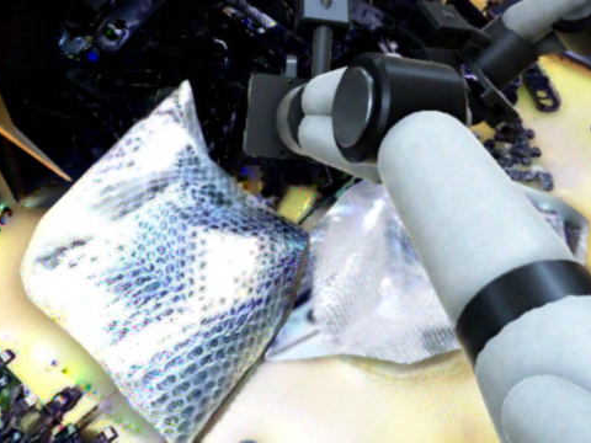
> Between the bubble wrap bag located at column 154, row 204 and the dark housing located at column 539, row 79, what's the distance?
48.6 cm.
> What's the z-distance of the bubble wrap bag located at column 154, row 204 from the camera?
60.8 cm.
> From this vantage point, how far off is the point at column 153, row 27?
69.9 cm.
